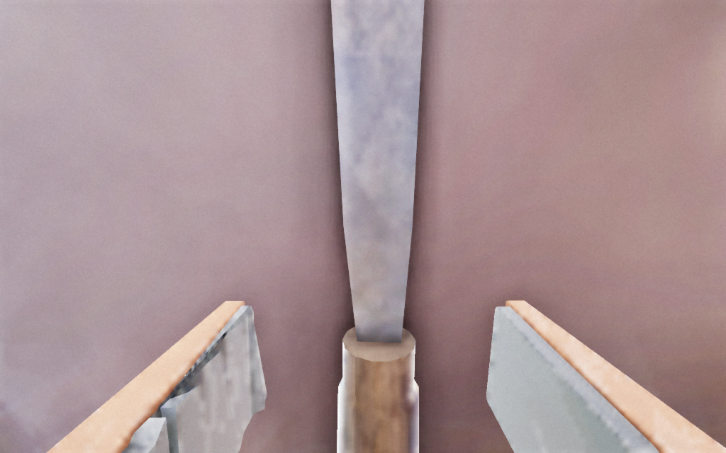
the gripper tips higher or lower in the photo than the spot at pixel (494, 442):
Higher.
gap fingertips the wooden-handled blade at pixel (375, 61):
7.3 centimetres.
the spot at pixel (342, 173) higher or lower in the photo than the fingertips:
Higher.
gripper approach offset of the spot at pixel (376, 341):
1.6 centimetres.
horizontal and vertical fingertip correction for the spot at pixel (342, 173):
0.8 centimetres left / 4.2 centimetres up.
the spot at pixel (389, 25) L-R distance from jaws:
0.4 centimetres right.
